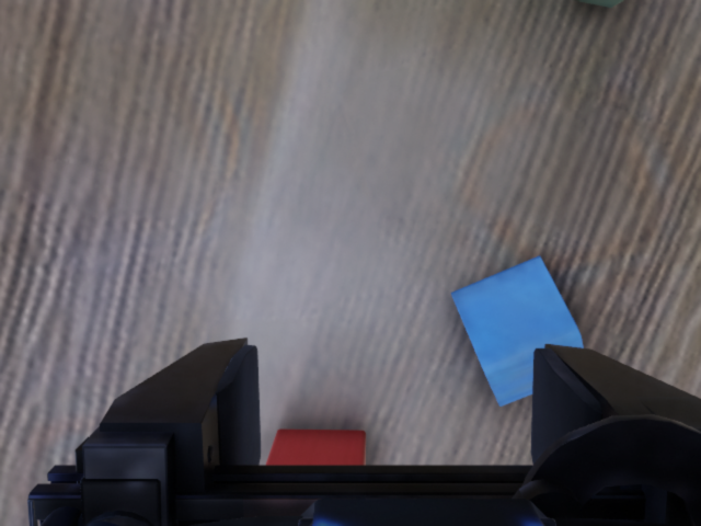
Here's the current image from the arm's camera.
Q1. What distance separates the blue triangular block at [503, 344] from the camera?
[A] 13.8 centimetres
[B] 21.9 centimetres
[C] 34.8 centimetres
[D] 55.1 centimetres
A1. B

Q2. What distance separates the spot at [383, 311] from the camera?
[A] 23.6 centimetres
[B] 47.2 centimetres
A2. A

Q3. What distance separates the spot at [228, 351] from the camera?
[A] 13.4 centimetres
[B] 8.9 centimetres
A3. A

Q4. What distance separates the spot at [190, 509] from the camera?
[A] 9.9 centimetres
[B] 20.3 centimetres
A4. A

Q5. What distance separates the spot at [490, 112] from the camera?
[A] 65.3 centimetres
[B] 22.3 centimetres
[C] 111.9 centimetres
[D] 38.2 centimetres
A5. B

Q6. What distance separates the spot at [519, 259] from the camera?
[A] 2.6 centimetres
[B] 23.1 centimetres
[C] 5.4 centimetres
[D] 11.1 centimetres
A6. B

